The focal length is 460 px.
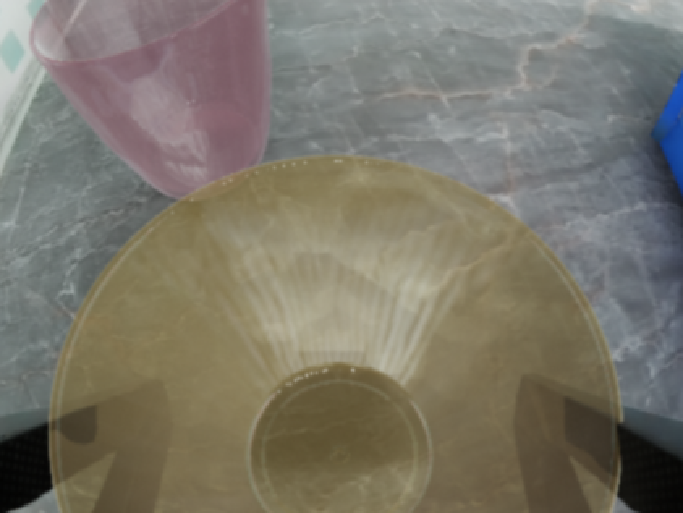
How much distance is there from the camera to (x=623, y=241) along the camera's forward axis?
18.1 centimetres

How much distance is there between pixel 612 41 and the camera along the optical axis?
24.3 cm

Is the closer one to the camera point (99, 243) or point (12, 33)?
point (99, 243)

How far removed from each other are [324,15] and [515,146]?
5.36 inches

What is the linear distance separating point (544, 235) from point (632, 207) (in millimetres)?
54

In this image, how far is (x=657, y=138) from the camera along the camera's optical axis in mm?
203

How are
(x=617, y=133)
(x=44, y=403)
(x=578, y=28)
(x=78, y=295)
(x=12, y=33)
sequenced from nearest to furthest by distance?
(x=44, y=403)
(x=78, y=295)
(x=617, y=133)
(x=578, y=28)
(x=12, y=33)

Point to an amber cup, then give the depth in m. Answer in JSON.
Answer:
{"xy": [364, 371], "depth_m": 0.144}

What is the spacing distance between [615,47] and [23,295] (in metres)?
0.359

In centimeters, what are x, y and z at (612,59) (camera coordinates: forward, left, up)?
(23.4, -16.6, 12.4)

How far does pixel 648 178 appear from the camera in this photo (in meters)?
0.196

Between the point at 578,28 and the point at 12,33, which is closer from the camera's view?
the point at 578,28

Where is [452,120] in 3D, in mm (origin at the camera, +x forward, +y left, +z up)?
(209, -52, 65)

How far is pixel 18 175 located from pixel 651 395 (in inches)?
12.64

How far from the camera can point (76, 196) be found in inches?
7.78

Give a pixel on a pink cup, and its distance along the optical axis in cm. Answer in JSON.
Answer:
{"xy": [149, 10], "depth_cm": 16.7}

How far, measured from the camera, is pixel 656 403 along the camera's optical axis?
149 mm

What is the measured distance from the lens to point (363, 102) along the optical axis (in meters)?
0.215

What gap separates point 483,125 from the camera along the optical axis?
0.683ft
